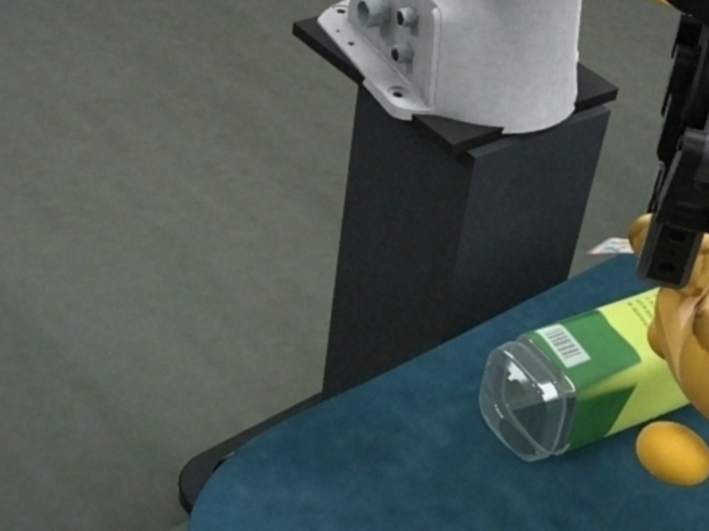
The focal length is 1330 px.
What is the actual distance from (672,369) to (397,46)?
478 millimetres

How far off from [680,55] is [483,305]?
595mm

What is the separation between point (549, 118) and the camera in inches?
39.16

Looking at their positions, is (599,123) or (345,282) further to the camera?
(345,282)

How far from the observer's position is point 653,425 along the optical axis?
1.805 ft

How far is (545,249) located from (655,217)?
580 millimetres

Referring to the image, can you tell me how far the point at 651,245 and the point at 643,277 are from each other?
1.7cm

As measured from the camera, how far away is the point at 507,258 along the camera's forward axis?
106.6 cm

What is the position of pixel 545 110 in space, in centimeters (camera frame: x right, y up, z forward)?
(14.2, 11.5, 99.0)

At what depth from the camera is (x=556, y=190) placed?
1.053 m

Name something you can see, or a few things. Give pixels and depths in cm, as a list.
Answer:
- clear bottle [553, 370]: 70.8 cm

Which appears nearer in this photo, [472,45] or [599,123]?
[472,45]

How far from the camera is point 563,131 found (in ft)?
3.322

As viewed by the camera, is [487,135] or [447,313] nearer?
[487,135]

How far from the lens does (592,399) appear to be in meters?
0.710

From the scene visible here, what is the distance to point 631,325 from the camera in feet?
2.430

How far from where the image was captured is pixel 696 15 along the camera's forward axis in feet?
1.550

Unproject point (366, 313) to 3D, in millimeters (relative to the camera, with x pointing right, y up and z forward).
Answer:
(11, -42, 1153)
